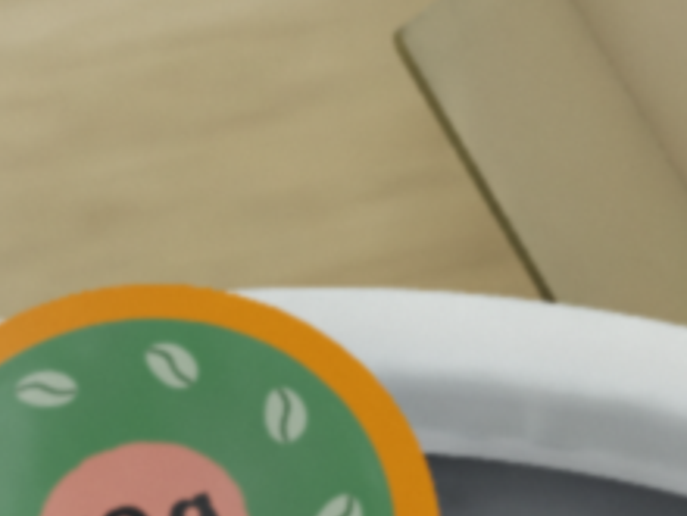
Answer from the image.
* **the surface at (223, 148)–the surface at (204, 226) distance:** 0.9 inches
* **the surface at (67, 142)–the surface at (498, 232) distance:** 4.1 inches
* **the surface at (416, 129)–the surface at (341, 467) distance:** 12.4 inches
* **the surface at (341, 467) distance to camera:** 7.1 inches
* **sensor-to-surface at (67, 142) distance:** 19.2 inches
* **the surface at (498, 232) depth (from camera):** 18.6 inches
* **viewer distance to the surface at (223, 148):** 19.2 inches
